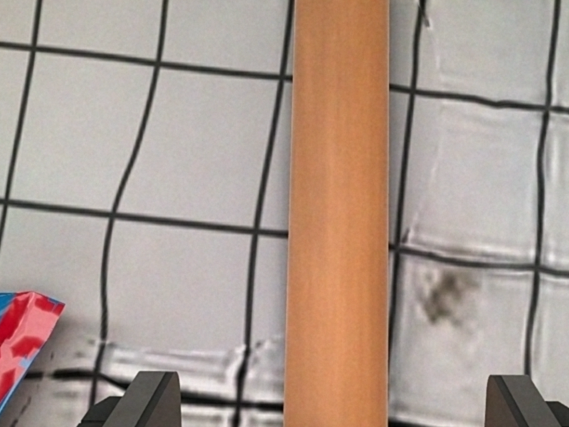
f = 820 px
- In the wrist-mounted camera's frame, is an up or a down shift needed to point at the wooden stick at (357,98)?
A) up
B) down
- A
- Sideways, where's the surface at (295,425) compared to the fingertips in m? No need to be exact.
- Left: 0.01 metres.
- The surface at (381,426) is the target. How far do I shift sideways and vertically to align?
A) right: 0.01 metres / down: 0.02 metres
B) right: 0.01 metres / up: 0.02 metres
- A
- Distance, please: fingertips to the surface at (341,392).
A) 0.04 metres
B) 0.02 metres
- A
- Along the gripper's pointing direction, how far is the fingertip plane from the wooden stick?
A) 0.13 metres
B) 0.07 metres
- B
- How far forward along the tool axis does the surface at (381,426) sit relative to the gripper's fingertips in m? No need to be exact.
- 0.04 metres.
- Does the TCP fall short of the surface at (295,425) after 0.054 metres along its heading?
A) Yes
B) No
- B
